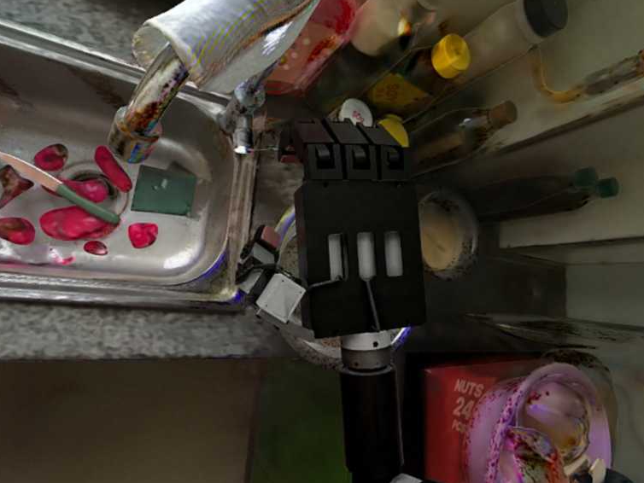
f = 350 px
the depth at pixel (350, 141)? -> 0.317 meters
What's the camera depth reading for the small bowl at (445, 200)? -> 0.721 meters
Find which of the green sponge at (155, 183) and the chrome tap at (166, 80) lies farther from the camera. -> the green sponge
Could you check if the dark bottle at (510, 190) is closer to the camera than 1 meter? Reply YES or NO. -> YES
